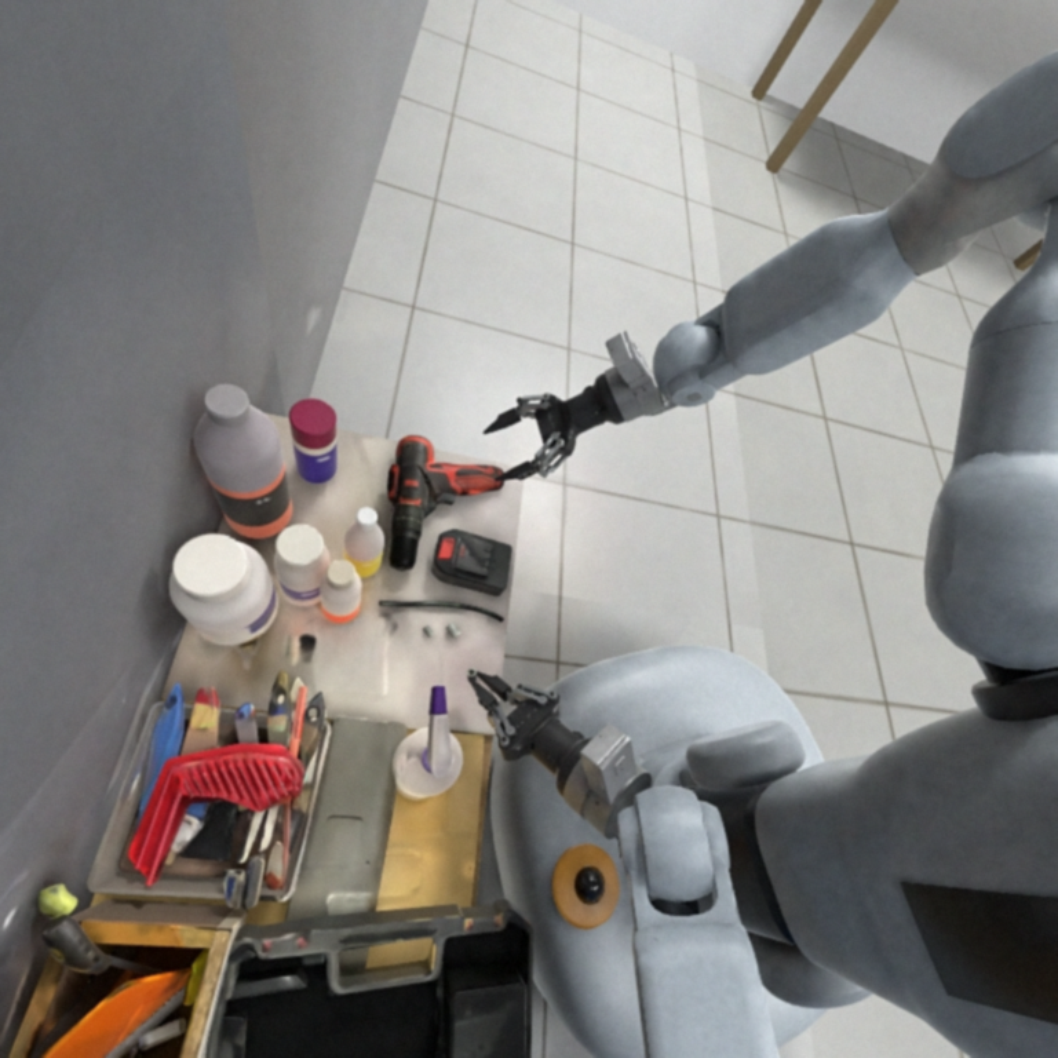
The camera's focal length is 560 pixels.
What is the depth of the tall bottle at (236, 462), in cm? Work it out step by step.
True size ≈ 8.7 cm
Opposite edges: (207, 476), (280, 444)
Size in the image = √((280 − 207)² + (476 − 444)²) = 80 px
Distance from the camera = focal length × true size / size in the image = 560 × 8.7 / 80 = 60.9 cm
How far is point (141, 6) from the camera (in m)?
0.368
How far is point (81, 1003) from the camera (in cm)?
47.7
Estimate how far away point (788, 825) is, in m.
0.533
